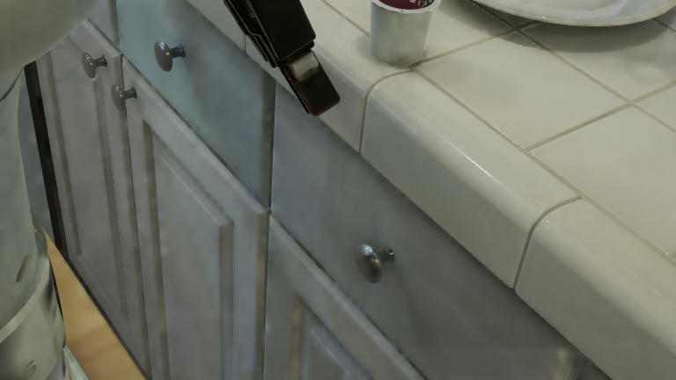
Let me know the depth of the spot at pixel x=213, y=62.
A) 0.804 metres
B) 0.526 metres
C) 0.344 metres
A)

In this image, which is closer: the spot at pixel x=467, y=172 or the spot at pixel x=282, y=182?
A) the spot at pixel x=467, y=172
B) the spot at pixel x=282, y=182
A)

Assess if the spot at pixel x=100, y=162 is at a larger distance from the camera than the spot at pixel x=592, y=164.
A) Yes
B) No
A)

From this vantage point, how far off is the spot at pixel x=626, y=376?
A) 0.874 metres
B) 1.597 metres
C) 0.479 metres
D) 0.262 metres
C)

